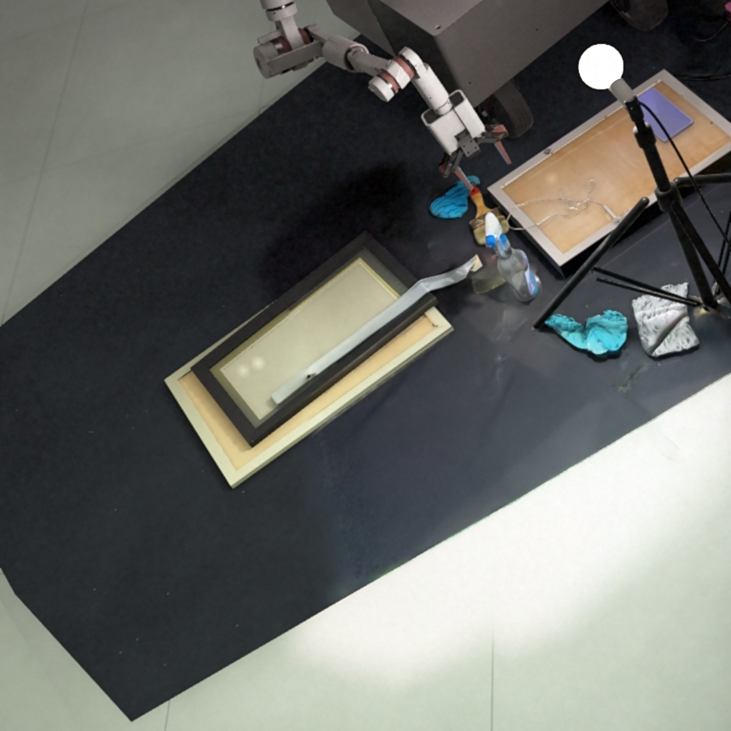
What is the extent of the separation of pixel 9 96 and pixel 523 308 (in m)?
1.852

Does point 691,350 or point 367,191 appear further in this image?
point 367,191

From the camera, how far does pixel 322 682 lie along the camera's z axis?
109.12 inches

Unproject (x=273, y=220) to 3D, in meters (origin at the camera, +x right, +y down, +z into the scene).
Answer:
(-0.200, -0.316, 3.581)

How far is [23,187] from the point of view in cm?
405.5

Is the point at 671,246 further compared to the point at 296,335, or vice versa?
the point at 296,335

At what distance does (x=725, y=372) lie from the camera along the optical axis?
2.830m

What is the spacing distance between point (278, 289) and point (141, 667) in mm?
879

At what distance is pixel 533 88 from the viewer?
350.1cm

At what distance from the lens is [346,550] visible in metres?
2.926

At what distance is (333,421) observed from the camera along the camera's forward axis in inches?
123.44

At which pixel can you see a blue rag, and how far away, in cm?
(596,335), 297.6 cm

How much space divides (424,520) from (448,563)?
0.366ft

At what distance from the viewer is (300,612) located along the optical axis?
2882 mm

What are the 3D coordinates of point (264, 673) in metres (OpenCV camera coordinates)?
(-0.175, 0.531, 2.833)

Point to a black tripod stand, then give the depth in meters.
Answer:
(595,59), 2.571 meters

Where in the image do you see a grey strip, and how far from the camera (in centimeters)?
(363, 331), 321.7 centimeters

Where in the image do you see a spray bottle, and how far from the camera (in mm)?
(511, 267), 3075 mm

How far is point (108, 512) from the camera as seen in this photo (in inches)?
127.10

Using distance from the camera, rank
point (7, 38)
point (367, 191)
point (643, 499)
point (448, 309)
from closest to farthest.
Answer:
point (643, 499), point (448, 309), point (367, 191), point (7, 38)

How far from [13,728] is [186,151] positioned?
147.8cm
